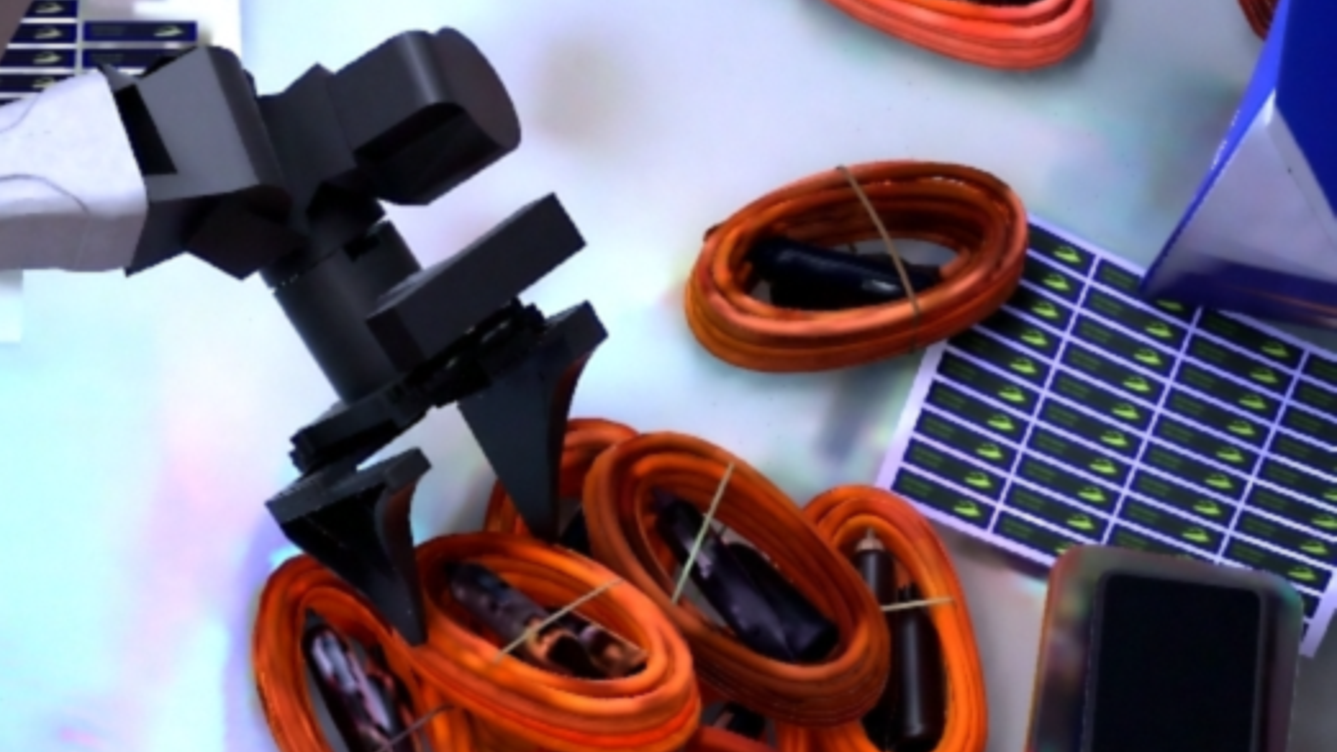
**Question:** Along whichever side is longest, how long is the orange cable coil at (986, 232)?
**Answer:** Around 0.15m.

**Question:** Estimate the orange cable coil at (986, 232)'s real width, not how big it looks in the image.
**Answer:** Around 0.09m.

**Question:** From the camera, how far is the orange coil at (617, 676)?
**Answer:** Around 2.32m.

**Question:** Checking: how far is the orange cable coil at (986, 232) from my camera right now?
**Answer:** Around 2.48m.

